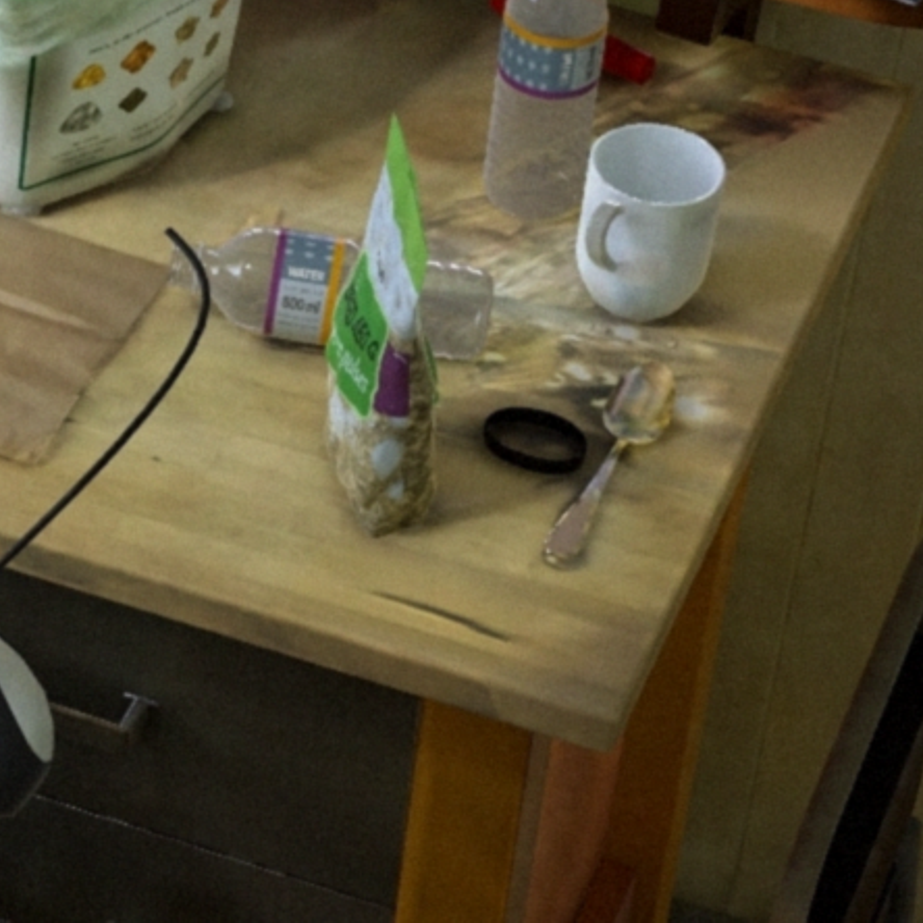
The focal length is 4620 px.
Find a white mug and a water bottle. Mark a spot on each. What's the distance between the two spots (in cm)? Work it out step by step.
White mug: at (630, 181), depth ≈ 278.6 cm
Water bottle: at (562, 19), depth ≈ 275.0 cm
Offset across the image ≈ 10.5 cm
Depth offset = 278.6 - 275.0 = 3.6 cm
Distance = sqrt(offset across the image^2 + depth offset^2) = sqrt(10.5^2 + 3.6^2) = 11.1 cm
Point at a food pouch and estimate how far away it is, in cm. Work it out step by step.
Location: (393, 252)
Edges: (378, 538), (387, 143)
Apparent span = sqrt((387 - 378)^2 + (538 - 143)^2) = 395 px
Actual span ≈ 22.2 cm
Distance = focal length * actual span / apparent span = 4620 * 22.2 / 395 = 259.7 cm
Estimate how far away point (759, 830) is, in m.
3.491
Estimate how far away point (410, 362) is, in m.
2.529
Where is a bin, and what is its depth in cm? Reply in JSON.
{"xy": [96, 5], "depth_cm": 271.3}
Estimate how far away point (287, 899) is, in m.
2.715
